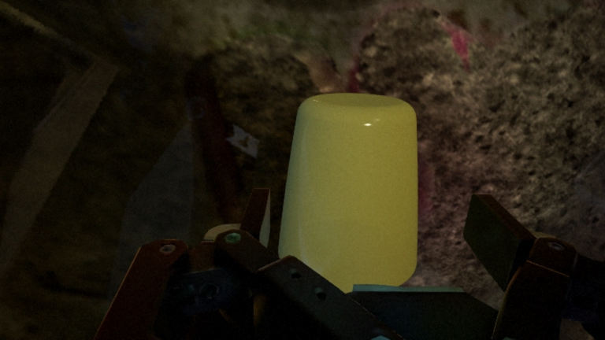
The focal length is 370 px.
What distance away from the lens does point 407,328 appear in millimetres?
85

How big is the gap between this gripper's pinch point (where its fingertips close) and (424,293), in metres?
0.077

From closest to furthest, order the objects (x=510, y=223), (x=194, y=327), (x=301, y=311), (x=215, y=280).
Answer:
(x=301, y=311), (x=215, y=280), (x=510, y=223), (x=194, y=327)

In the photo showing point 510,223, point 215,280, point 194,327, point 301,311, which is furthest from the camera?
point 194,327

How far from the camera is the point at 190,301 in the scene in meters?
0.111

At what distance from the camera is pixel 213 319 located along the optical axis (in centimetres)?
22.0

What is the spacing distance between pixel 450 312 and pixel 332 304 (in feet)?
0.104

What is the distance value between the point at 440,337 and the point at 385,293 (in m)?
0.017

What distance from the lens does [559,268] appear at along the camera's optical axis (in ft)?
0.338

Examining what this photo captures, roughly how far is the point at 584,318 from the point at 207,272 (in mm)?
114

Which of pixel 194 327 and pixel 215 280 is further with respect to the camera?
pixel 194 327

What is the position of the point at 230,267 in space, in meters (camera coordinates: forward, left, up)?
(0.105, 0.020, -0.027)

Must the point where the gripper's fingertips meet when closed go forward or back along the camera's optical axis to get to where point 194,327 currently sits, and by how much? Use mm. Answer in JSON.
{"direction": "forward", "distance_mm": 53}

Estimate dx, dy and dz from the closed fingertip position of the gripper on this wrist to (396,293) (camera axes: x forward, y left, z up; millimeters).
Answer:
(-74, 3, -20)

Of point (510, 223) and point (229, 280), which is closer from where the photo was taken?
point (229, 280)

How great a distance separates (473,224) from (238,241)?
10.0 cm

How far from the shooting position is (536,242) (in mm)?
116

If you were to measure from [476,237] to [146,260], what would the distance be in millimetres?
124

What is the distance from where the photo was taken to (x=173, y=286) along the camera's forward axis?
0.348ft

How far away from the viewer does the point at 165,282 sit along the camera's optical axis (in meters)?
0.094

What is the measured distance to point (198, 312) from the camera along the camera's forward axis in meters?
0.112

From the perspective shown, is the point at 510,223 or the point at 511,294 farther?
the point at 510,223

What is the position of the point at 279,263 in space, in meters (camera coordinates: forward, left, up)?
(0.095, 0.006, -0.024)

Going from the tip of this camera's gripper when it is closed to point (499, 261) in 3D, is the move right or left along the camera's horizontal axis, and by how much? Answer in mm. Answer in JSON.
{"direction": "right", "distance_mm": 43}

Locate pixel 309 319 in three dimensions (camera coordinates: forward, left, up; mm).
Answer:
(80, -2, -32)

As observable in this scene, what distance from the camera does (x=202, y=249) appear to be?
11.7cm
